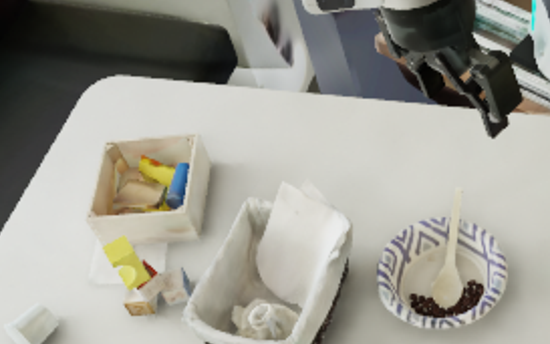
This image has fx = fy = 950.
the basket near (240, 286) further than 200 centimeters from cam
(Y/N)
N

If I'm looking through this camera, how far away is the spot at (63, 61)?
Looks like 193.4 centimeters.

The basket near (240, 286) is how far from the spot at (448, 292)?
They're about 25.2 centimeters apart.

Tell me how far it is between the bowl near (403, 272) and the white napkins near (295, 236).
About 13.9 centimeters apart.

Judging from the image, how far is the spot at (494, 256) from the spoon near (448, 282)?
They're about 6.6 centimeters apart.

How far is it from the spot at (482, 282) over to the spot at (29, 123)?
That's roughly 103.7 centimeters.

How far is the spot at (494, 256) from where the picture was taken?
Somewhere near 109.1 centimeters.

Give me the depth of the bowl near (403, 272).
114.2 centimeters from the camera.

